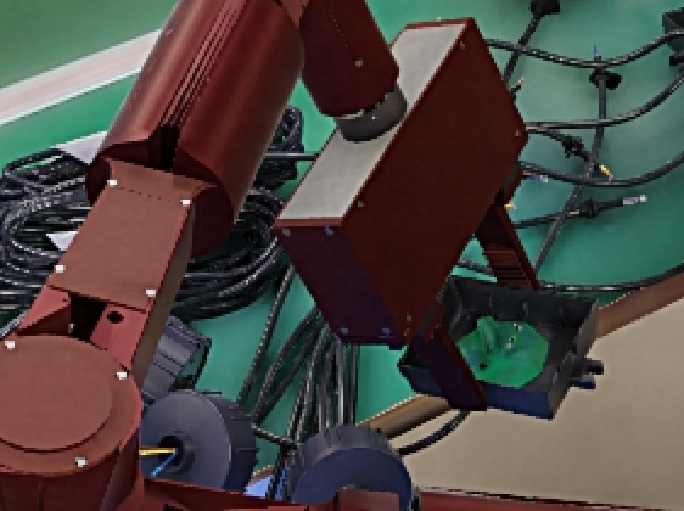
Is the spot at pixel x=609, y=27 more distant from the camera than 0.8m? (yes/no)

yes

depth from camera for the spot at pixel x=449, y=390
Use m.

The camera is 1.07m from the spot at pixel x=449, y=390.

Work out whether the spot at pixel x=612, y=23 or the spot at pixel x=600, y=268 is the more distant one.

The spot at pixel x=612, y=23 lies farther out.

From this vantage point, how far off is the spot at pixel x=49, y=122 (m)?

Roughly 1.45m from the viewpoint.

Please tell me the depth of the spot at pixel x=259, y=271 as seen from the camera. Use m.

Roughly 1.30m from the viewpoint.

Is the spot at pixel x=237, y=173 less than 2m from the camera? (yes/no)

yes

